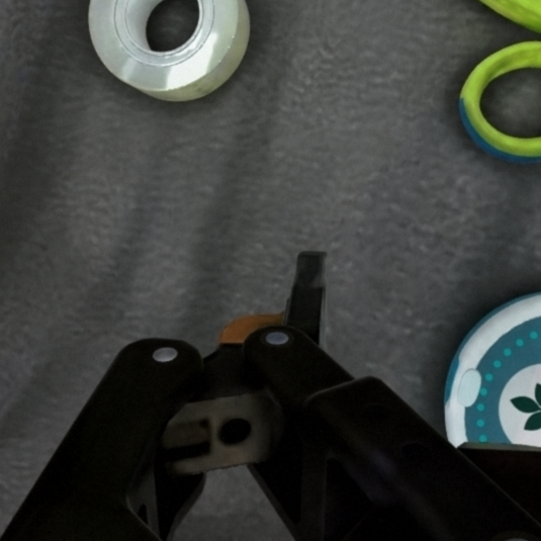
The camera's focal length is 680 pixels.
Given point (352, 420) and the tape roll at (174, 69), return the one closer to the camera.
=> Point (352, 420).
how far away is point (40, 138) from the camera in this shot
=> About 255 mm.
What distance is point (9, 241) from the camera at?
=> About 258 mm.
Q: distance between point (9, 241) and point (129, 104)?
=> About 67 mm.
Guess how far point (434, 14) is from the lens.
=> About 230 mm.
